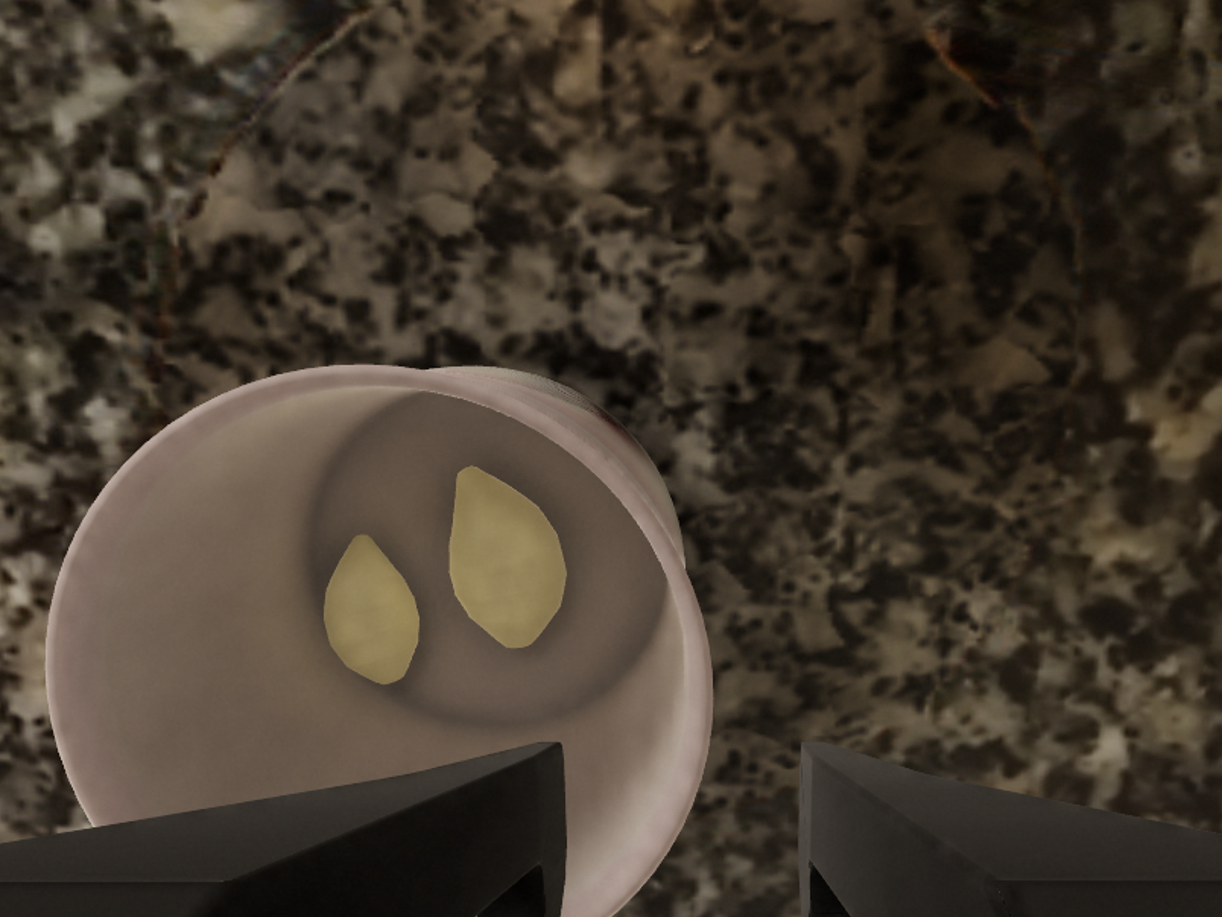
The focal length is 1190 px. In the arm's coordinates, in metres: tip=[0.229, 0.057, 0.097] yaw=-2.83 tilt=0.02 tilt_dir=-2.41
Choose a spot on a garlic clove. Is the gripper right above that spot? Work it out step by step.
Garlic clove: pixel (529, 566)
Where the gripper would land: (690, 626)
Error right in the image ≈ -0.034 m
Error up in the image ≈ -0.010 m (measured parallel to the ground, though from here the point appears above the landing spot)
Image right, in the arm's axes = (cos(yaw), sin(yaw)) = (cos(-2.83), sin(-2.83)) = (-0.952, -0.307)
Image up, in the arm's axes = (-sin(yaw), cos(yaw)) = (0.307, -0.952)
Move = error right × image right + error up × image up = -0.034 × (-0.952, -0.307) + (-0.010) × (0.307, -0.952) = (0.029, 0.020) m
Target = tip + move = (0.229, 0.057) + (0.029, 0.020) = (0.258, 0.077) m
Distance to move = √(0.029² + 0.020²) = 0.035 m
Lined up (within 0.02 m)? 0.035 ≥ 0.02, so no
